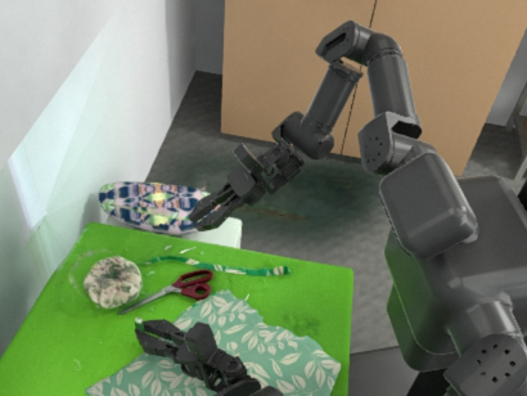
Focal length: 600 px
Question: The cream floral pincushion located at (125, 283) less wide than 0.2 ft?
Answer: Nope

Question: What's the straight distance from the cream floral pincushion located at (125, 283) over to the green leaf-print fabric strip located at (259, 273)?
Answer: 1.1 ft

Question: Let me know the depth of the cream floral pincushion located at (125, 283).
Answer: 4.4 ft

